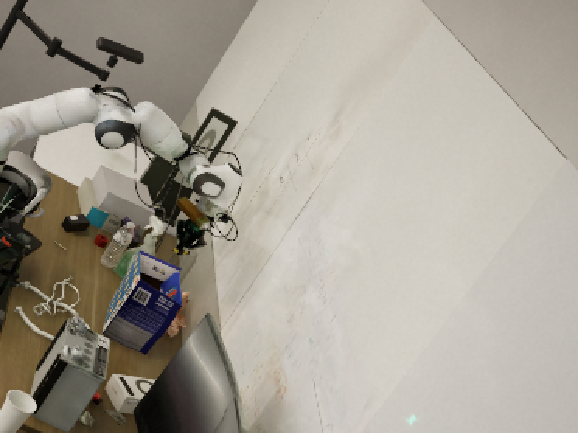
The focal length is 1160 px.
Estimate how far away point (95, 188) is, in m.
4.653
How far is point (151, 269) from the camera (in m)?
4.005
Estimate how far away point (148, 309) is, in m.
3.825
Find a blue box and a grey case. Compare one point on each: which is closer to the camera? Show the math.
Blue box: pixel (137, 312), depth ≈ 382.5 cm
Grey case: pixel (59, 393), depth ≈ 318.7 cm
Depths: 318.7 < 382.5
Answer: grey case
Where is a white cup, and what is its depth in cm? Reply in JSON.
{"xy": [5, 421], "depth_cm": 301.8}
